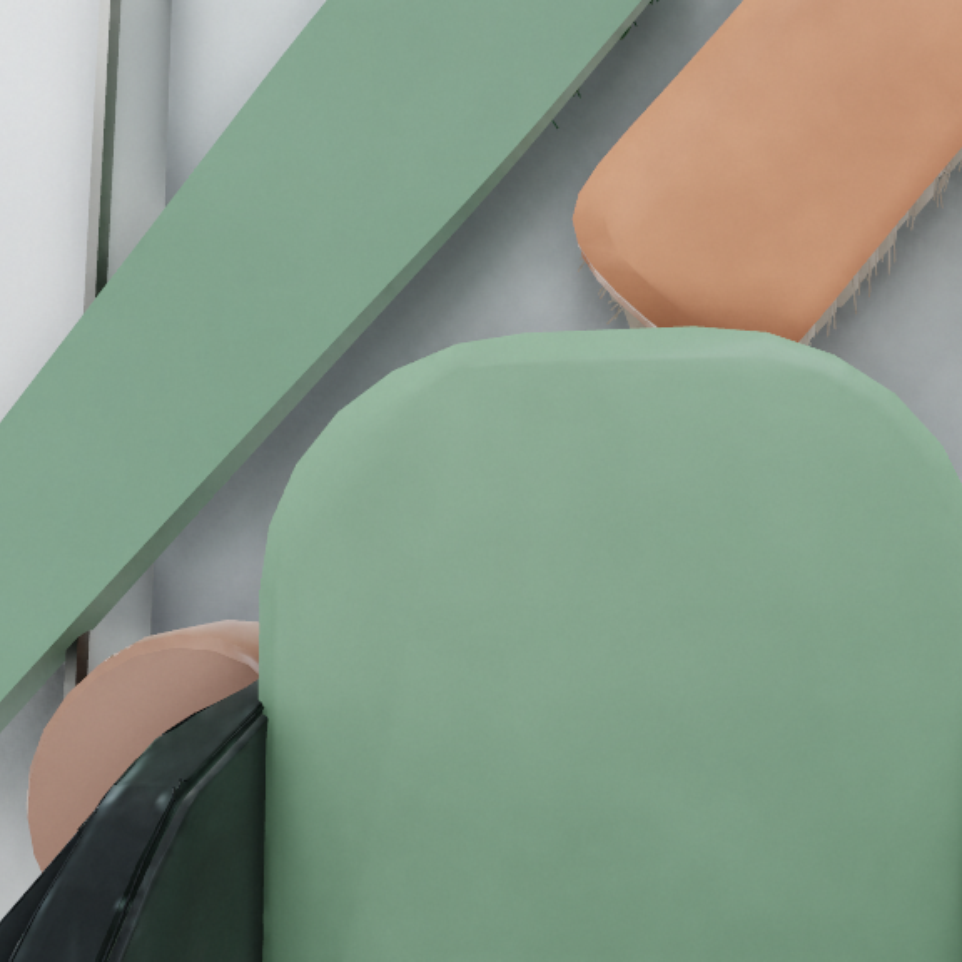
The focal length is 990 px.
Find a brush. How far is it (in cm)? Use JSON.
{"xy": [820, 181], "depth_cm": 12.3}
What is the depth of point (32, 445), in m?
0.132
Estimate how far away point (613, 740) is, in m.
0.095
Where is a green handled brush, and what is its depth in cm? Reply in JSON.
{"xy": [119, 480], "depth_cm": 13.1}
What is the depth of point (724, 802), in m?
0.094
